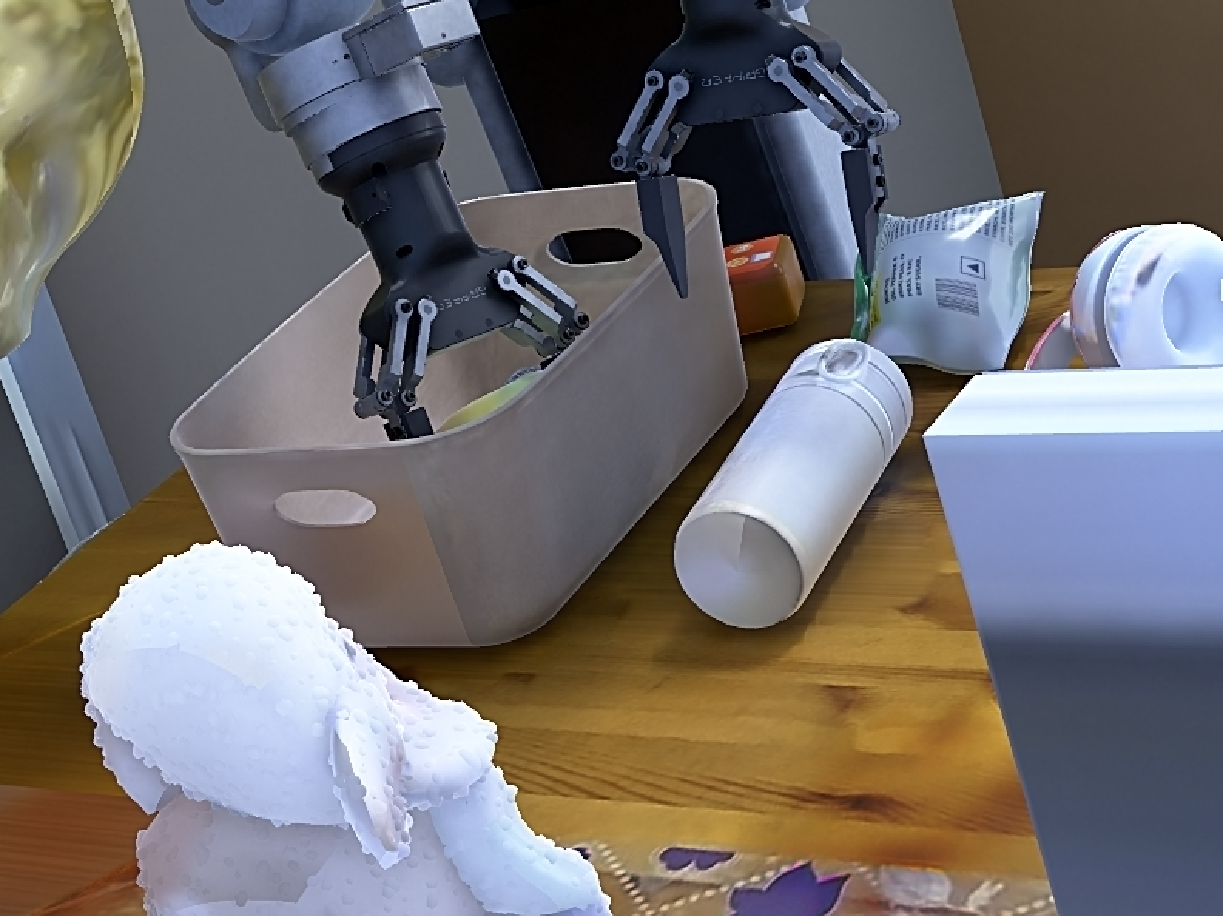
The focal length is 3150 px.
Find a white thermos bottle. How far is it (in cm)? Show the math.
Pixel: (788, 511)
Edge pixels: (736, 444), (852, 521)
Size in pixels = √((852 − 736)² + (521 − 444)²) = 139 px
Actual size ≈ 6.5 cm
Depth = focal length × actual size / size in pixels = 3150 × 6.5 / 139 = 147.3 cm
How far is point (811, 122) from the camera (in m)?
2.087
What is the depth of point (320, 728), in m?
1.121
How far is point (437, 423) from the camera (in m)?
1.747
